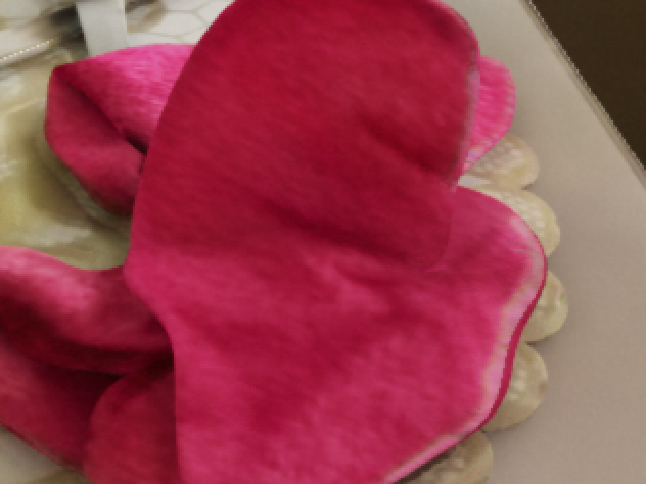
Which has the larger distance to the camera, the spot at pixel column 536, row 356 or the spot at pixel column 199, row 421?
The spot at pixel column 536, row 356 is the farther one.
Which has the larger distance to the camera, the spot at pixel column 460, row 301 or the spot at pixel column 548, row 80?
The spot at pixel column 548, row 80 is the farther one.
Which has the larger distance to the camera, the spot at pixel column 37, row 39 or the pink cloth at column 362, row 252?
The spot at pixel column 37, row 39 is the farther one.
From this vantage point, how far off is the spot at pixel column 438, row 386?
Its depth is about 27.4 centimeters.
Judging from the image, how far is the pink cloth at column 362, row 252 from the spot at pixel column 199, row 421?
~5.8 centimeters
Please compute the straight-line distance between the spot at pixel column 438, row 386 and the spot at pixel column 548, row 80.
~18.3 centimeters
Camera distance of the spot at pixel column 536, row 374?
30.6 centimeters from the camera.
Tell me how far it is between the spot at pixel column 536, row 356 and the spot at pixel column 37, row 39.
Around 19.1 centimeters.
